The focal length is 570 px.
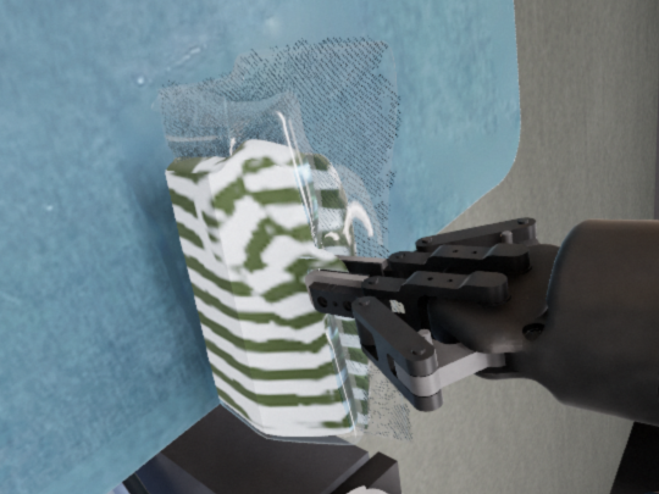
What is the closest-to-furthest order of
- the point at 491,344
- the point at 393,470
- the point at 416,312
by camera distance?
1. the point at 491,344
2. the point at 416,312
3. the point at 393,470

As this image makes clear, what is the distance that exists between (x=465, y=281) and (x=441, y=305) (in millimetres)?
14

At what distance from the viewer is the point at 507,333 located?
0.700 feet

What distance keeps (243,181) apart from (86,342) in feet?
0.518

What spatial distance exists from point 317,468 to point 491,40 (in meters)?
0.496

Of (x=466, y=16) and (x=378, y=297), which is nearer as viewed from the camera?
(x=378, y=297)

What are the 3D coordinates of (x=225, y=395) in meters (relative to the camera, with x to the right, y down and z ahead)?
(-0.073, 0.105, 0.391)

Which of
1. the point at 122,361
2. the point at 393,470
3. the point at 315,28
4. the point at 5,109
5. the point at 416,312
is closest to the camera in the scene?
the point at 416,312

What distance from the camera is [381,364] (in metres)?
0.241

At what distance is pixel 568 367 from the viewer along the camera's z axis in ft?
0.667

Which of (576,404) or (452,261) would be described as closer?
(576,404)

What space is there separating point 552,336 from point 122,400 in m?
0.289

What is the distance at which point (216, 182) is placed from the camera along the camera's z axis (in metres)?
0.296

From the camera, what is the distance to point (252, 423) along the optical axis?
375mm

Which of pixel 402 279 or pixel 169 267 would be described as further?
pixel 169 267

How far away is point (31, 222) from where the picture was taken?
0.321m

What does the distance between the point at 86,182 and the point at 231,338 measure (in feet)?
0.425

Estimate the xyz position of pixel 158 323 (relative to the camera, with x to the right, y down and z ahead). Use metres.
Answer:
(-0.120, 0.054, 0.390)

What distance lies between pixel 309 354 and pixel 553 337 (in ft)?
0.531

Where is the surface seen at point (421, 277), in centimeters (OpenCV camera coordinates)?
(4.0, 1.4, 25.4)

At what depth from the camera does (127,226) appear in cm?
36.5

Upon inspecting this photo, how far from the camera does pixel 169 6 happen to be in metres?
0.369

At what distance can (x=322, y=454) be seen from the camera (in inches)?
23.70
